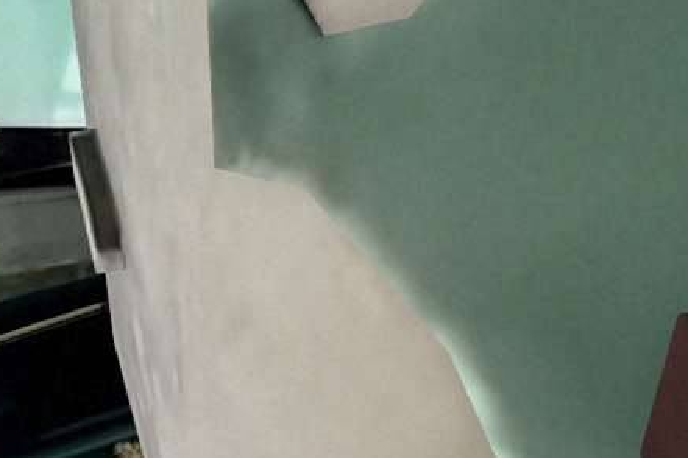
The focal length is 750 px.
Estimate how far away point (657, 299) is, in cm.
8.6
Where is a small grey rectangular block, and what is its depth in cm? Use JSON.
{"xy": [113, 256], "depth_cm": 72.8}
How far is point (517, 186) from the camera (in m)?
0.108
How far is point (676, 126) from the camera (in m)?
0.080
